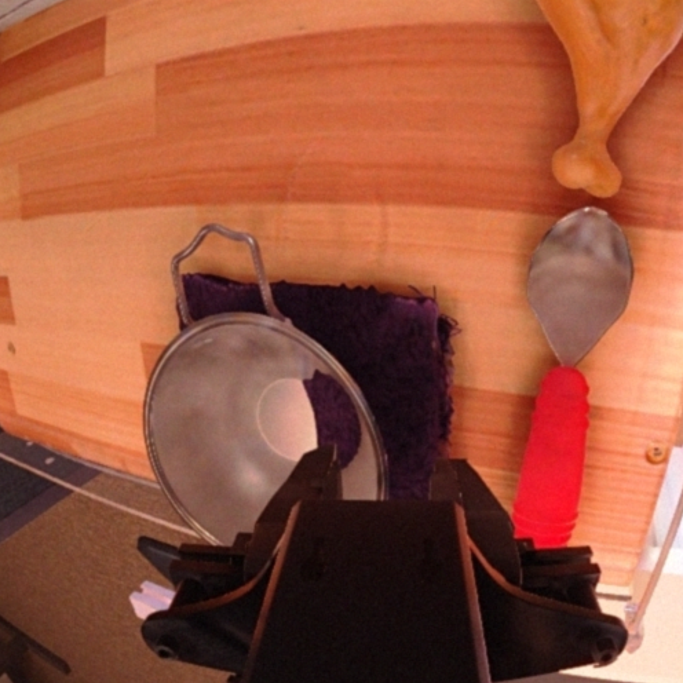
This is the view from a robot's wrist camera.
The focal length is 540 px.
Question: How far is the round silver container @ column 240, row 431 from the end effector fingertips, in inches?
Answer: ~3.1 inches

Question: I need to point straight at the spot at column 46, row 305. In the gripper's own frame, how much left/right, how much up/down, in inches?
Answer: 7.1 inches to the left, 1.5 inches up

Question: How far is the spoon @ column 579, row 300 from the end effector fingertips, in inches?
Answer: ~3.2 inches

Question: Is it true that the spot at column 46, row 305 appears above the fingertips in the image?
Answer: yes

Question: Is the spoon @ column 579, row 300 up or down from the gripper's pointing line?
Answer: up

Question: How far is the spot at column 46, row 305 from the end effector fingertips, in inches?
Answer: ~8.3 inches

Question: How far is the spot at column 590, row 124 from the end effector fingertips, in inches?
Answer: ~4.6 inches

